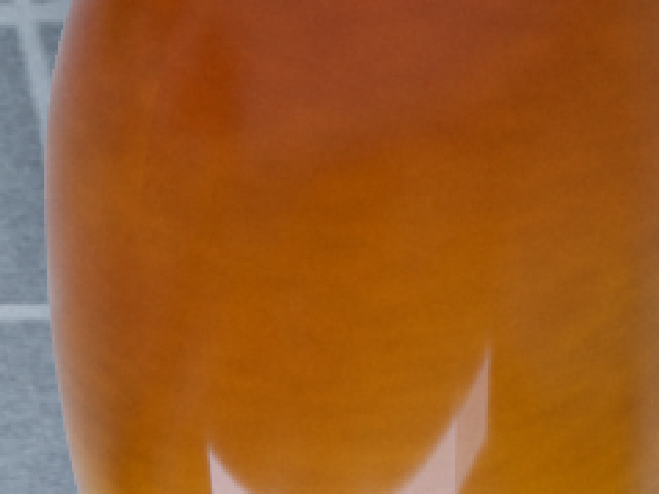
Between the spot at (569, 64) and the orange mango seen at (453, 448), what's the distance in centimetres? approximately 3.1 cm
The spot at (216, 208) and the spot at (630, 429): distance in centimetres? approximately 4.1 cm
Where along the depth axis is the orange mango seen at (453, 448), counting from the camera in centimetres? approximately 11.3 cm
Need depth of the spot at (271, 263) from the camera. In centimetres, please. approximately 10.8 cm
Let me know the depth of the spot at (216, 208). In centimetres, please. approximately 10.8 cm
